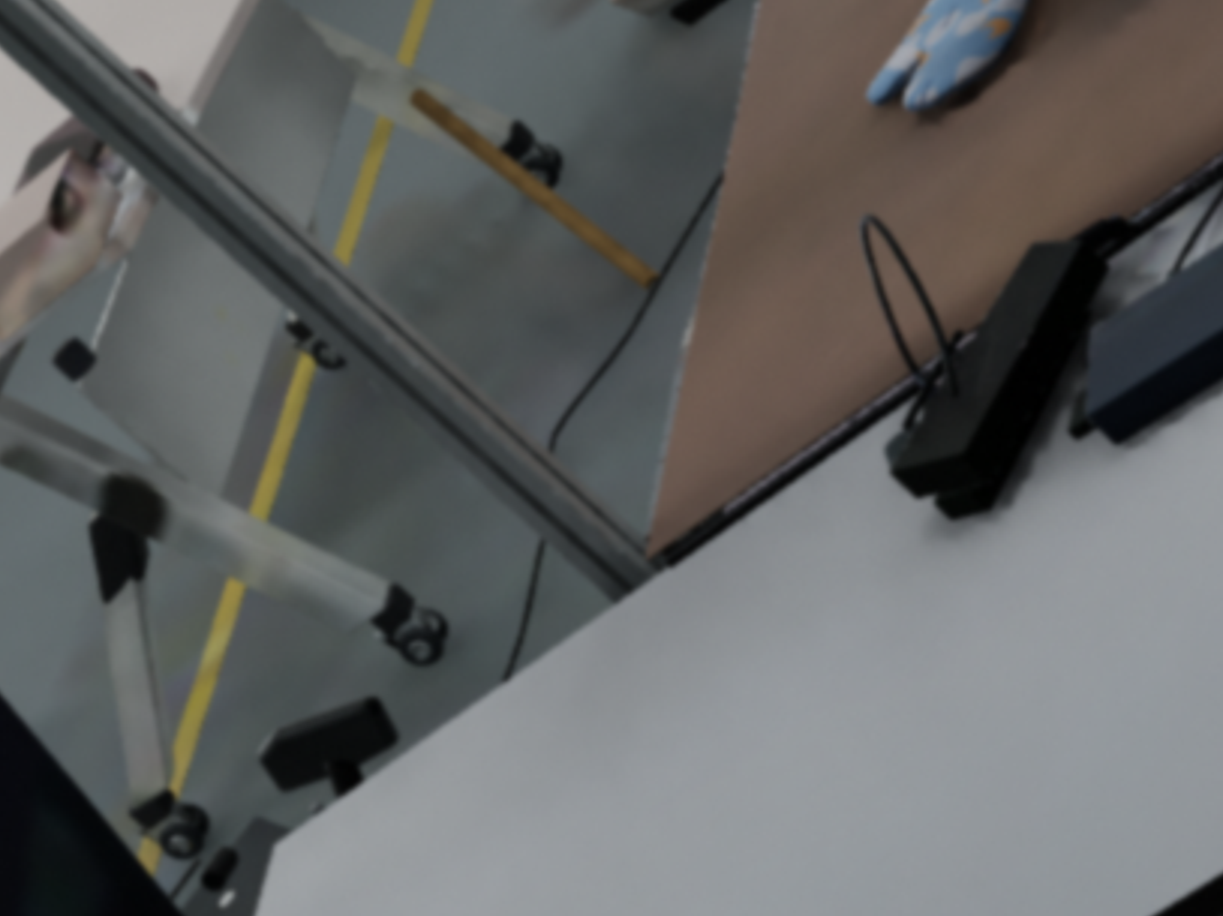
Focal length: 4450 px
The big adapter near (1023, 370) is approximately 7 centimetres in width.
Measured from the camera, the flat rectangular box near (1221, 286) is 294 centimetres away.
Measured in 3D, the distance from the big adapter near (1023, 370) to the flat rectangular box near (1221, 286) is 18 centimetres.
